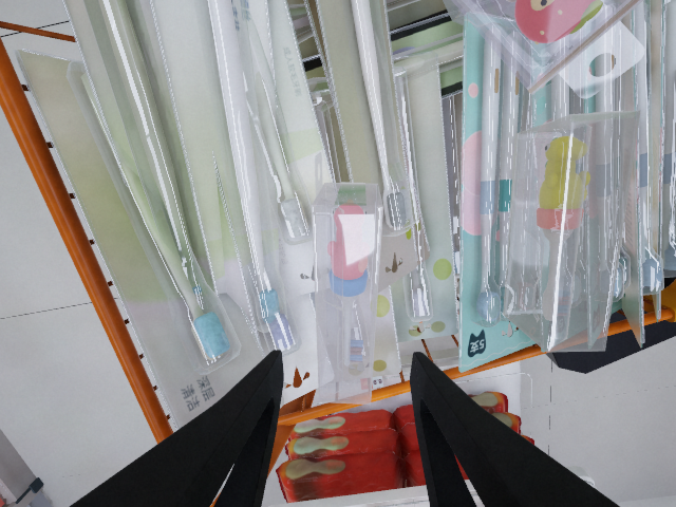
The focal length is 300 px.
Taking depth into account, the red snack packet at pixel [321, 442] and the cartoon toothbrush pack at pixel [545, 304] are 110 cm apart.
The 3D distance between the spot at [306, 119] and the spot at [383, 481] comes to 110 cm.
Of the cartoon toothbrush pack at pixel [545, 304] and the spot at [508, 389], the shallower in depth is the cartoon toothbrush pack at pixel [545, 304].
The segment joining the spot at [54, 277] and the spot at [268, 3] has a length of 135 cm.
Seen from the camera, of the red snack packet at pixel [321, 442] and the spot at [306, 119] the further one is the red snack packet at pixel [321, 442].
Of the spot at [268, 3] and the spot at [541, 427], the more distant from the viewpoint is the spot at [541, 427].
